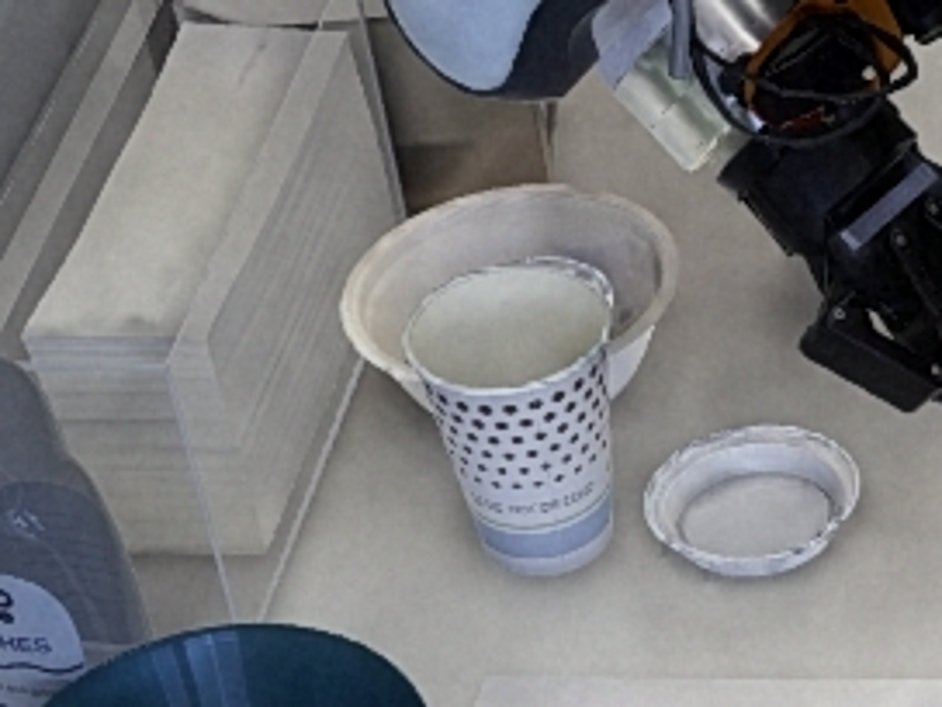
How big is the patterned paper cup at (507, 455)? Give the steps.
True size ≈ 13.3 cm
Opposite edges: (507, 263), (507, 571)
Size in pixels = 571 − 263 = 308 px
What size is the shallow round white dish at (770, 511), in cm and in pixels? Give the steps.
True size ≈ 9.5 cm
Opposite edges: (644, 500), (858, 500)
Size in pixels = 858 − 644 = 214 px
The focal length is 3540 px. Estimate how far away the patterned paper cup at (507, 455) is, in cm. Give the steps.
Depth = focal length × true size / size in pixels = 3540 × 13.3 / 308 = 152.9 cm
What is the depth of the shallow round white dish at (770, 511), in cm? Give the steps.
Depth = focal length × true size / size in pixels = 3540 × 9.5 / 214 = 157.1 cm
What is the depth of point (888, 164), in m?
1.477
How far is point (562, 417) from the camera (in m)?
1.481
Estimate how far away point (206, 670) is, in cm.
144.4
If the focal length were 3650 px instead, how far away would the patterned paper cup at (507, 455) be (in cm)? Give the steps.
Depth = focal length × true size / size in pixels = 3650 × 13.3 / 308 = 157.6 cm
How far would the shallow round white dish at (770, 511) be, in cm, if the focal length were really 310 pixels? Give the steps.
Depth = focal length × true size / size in pixels = 310 × 9.5 / 214 = 13.8 cm
